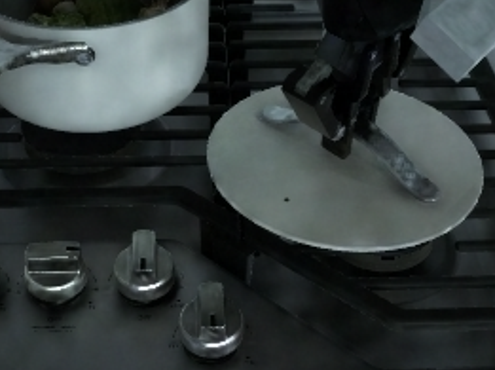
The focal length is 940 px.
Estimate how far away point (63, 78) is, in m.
0.716
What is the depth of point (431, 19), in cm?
49.3
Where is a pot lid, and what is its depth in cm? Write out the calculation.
Location: (289, 173)
Endpoints: (208, 165), (483, 174)
Size in the image = √((483 − 208)² + (174 − 165)²) = 275 px
Physical size ≈ 19.8 cm
Depth = focal length × physical size / size in the image = 940 × 19.8 / 275 = 67.7 cm
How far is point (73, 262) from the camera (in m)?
0.652
